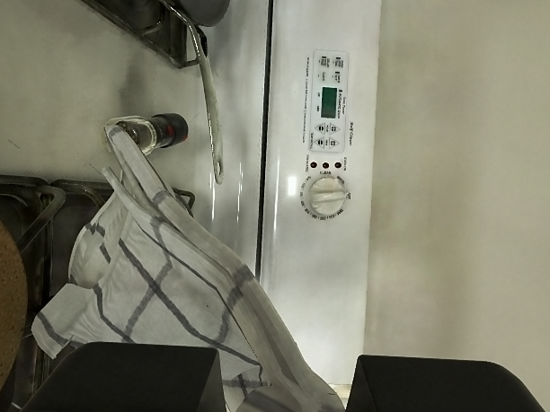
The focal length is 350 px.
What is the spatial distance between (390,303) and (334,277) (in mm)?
267

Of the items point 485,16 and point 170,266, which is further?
point 485,16

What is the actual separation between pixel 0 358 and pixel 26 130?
171mm

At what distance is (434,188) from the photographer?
686 millimetres

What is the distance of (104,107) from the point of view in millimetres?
363

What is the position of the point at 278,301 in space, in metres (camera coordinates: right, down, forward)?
(0.004, 0.137, 0.508)

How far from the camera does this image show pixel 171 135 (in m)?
0.419

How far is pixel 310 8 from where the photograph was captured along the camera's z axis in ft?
1.636

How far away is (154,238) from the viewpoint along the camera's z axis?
14.0 centimetres

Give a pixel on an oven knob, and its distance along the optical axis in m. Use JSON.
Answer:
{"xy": [330, 192], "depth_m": 0.482}

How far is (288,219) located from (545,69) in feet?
1.817

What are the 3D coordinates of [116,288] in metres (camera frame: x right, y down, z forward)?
(-0.079, 0.041, 0.174)

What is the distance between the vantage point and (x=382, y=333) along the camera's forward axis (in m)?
0.719

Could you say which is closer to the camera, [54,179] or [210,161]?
[54,179]

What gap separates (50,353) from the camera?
0.205m

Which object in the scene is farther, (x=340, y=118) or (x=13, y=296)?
(x=340, y=118)

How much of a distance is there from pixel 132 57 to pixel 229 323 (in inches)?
14.41

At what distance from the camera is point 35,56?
28.5 cm
